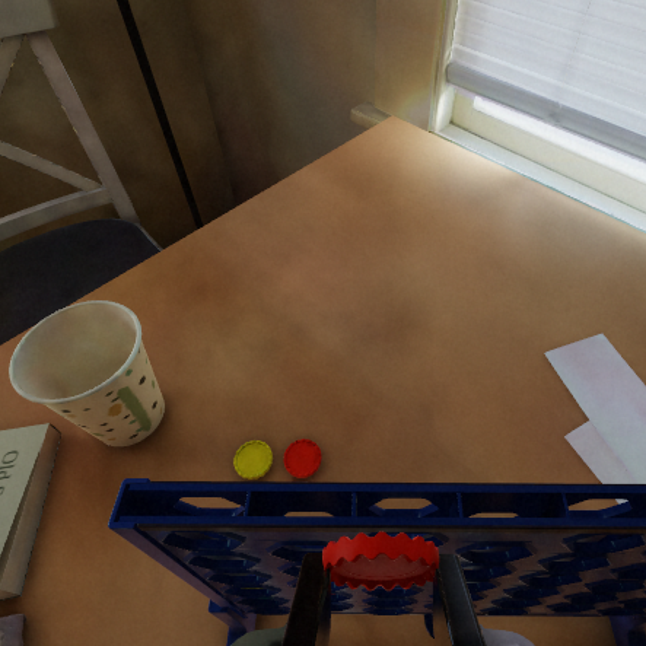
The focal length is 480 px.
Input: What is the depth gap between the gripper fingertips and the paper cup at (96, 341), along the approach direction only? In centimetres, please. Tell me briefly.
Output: Still 27.2 cm.
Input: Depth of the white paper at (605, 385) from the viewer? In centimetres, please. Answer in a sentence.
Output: That's 45.9 cm.
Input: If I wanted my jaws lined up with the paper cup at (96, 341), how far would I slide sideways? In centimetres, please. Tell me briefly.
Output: Just about 23.4 cm left.
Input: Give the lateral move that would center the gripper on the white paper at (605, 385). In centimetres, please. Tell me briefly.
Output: Roughly 22.0 cm right.
